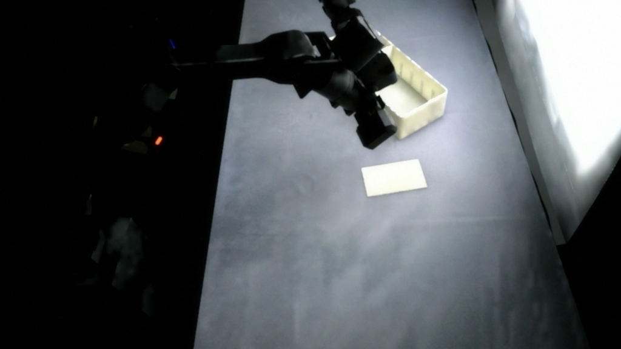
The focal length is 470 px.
What is the distance between the camera and the cream rectangular panel at column 407, row 178?
Answer:
90.0 centimeters
Figure out whether point column 127, row 178 or point column 507, row 196 is nearer the camera.
Answer:
Point column 507, row 196
70 centimeters: is point column 485, row 208 farther than that from the camera?
Answer:
Yep
Give me the range from the camera to point column 156, row 323.
Answer:
102.5 centimeters
Report the point-to-point distance between point column 485, row 208 and point column 507, row 196.
Answer:
4.8 centimeters
camera to point column 16, row 122 distance pls
Answer:
223.2 centimeters
How far is point column 7, row 305 from me, looking through this camera?
Answer:
168.1 centimeters
From where this photo was taken, how far away is point column 535, row 287?
Answer:
75.6 centimeters
